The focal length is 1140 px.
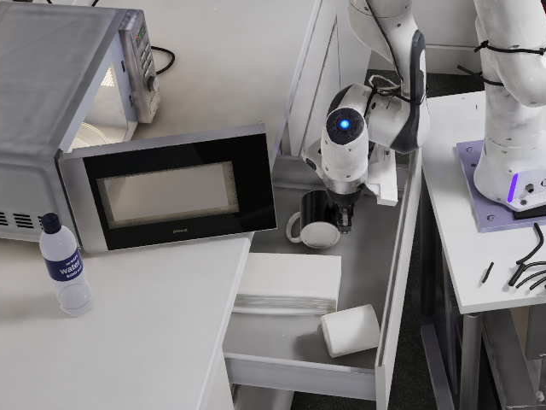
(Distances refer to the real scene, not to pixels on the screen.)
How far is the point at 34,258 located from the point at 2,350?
0.215m

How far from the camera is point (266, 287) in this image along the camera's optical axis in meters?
2.224

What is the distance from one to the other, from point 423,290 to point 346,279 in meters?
0.675

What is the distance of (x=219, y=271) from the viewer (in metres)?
2.064

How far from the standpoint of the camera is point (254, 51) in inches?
98.66

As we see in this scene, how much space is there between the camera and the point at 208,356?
1.931 meters

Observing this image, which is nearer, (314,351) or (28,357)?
(28,357)

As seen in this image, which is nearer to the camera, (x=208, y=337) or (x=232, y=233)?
(x=208, y=337)

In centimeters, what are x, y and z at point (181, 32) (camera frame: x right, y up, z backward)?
(-20.8, 39.0, -257.7)

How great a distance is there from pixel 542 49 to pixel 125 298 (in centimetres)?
85.8

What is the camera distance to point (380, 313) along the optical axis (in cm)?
221.9

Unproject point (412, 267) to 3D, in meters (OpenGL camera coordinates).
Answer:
(0.394, -0.177, -3.213)

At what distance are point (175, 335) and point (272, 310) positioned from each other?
1.034 ft

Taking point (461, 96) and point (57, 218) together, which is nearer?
point (57, 218)

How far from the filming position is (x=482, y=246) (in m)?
2.253

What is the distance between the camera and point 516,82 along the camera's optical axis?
202.1 cm

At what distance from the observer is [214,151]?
1.955 meters
